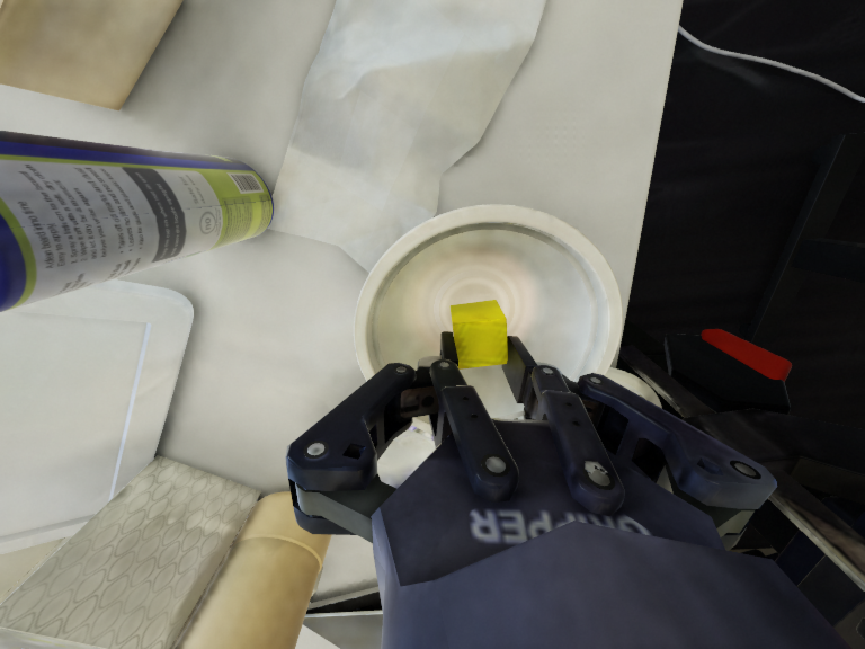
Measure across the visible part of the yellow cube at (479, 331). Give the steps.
Actual size ≈ 3.9 cm
Edge pixels: (476, 301), (484, 365)
Size in the image = √((484 − 476)² + (365 − 301)²) = 64 px
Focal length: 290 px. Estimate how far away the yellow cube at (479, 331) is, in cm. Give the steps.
Distance from the camera = focal length × actual size / size in the image = 290 × 3.9 / 64 = 17.7 cm
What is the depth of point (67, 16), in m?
0.12
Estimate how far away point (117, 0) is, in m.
0.13
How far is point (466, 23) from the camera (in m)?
0.15
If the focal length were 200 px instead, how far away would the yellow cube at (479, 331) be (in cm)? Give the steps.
Distance from the camera = focal length × actual size / size in the image = 200 × 3.9 / 64 = 12.2 cm
